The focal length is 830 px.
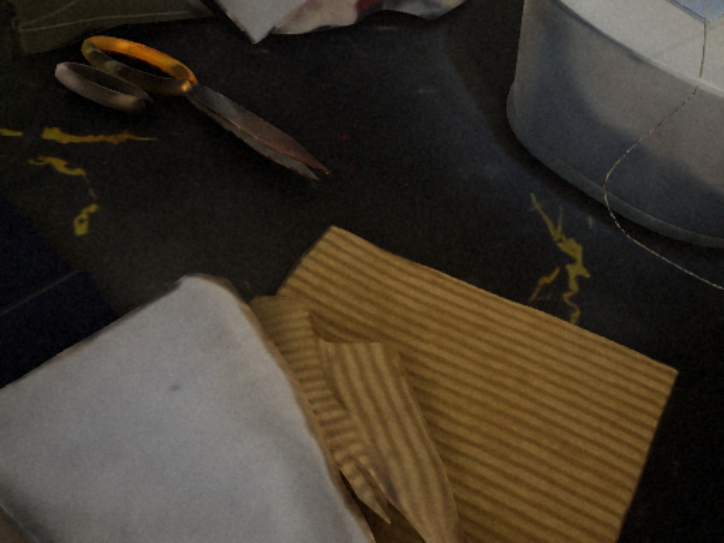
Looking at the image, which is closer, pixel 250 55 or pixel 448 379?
pixel 448 379

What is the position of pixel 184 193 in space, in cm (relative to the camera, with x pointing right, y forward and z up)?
(-8.5, 39.7, 3.8)

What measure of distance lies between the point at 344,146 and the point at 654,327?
6.90 inches

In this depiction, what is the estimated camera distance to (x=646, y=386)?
0.33 m

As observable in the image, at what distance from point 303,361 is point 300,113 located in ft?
0.57

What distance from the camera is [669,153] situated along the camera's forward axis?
1.165 feet

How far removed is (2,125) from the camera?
42.1cm

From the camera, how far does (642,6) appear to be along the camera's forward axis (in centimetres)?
35.9

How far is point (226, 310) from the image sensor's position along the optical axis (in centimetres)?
30.8

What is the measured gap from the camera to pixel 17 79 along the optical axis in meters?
0.45

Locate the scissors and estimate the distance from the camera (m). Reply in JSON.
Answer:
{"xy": [120, 85], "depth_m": 0.433}

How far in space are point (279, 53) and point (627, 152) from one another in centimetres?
21.3

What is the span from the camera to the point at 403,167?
0.42m

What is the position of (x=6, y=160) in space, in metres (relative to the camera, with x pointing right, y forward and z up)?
(-0.174, 0.404, 0.054)

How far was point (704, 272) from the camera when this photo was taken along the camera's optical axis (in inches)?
15.06

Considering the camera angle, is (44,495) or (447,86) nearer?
(44,495)

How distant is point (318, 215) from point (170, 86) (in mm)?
116

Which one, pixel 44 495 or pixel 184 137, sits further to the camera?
pixel 184 137
